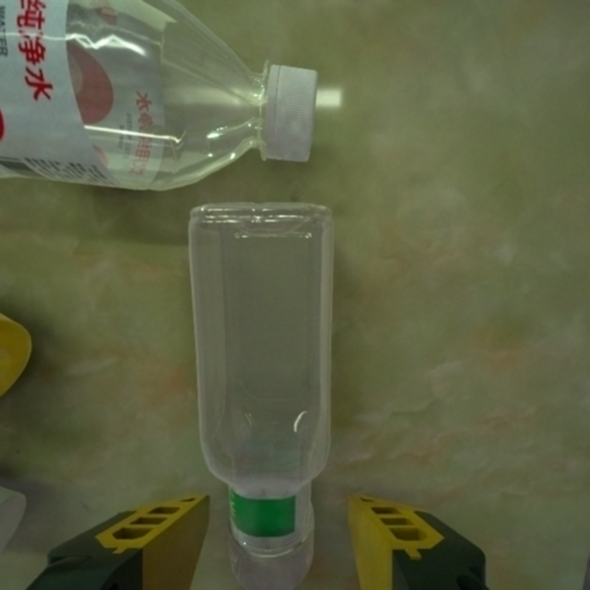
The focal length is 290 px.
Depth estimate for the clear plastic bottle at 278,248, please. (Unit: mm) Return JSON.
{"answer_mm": 97}
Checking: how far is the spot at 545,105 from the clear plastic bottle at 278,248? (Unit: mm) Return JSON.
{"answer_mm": 154}
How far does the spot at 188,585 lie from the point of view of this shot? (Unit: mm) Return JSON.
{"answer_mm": 114}
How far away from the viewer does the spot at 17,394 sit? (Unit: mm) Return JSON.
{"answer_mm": 162}
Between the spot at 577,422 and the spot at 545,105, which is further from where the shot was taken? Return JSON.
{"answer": "spot at 577,422"}
